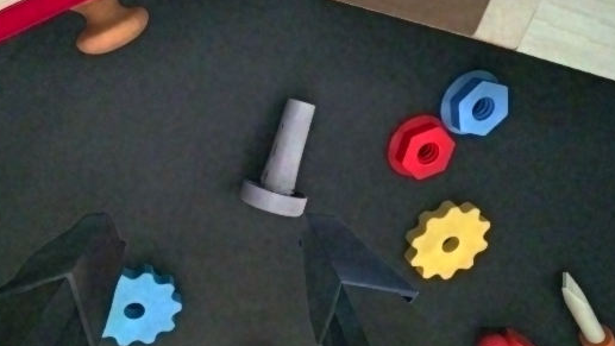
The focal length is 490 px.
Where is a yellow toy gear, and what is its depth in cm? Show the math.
Position in the image: (455, 219)
Endpoints: (416, 269), (478, 208)
Apparent size = √((478 − 416)² + (269 − 208)²) = 87 px
True size ≈ 5.4 cm
Distance from the camera = focal length × true size ÷ apparent size = 490 × 5.4 ÷ 87 = 30.4 cm
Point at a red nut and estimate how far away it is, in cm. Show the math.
Position in the image: (433, 157)
Endpoints: (408, 174), (433, 116)
Apparent size = √((433 − 408)² + (174 − 116)²) = 63 px
True size ≈ 3.4 cm
Distance from the camera = focal length × true size ÷ apparent size = 490 × 3.4 ÷ 63 = 26.4 cm
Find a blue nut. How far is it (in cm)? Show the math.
Position in the image: (489, 95)
Endpoints: (440, 102), (507, 102)
Apparent size = 507 − 440 = 67 px
True size ≈ 3.4 cm
Distance from the camera = focal length × true size ÷ apparent size = 490 × 3.4 ÷ 67 = 24.9 cm
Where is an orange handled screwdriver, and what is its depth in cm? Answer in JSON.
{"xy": [596, 338], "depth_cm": 36.3}
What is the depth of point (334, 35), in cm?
24.1
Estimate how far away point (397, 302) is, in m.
0.091
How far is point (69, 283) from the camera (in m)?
0.102
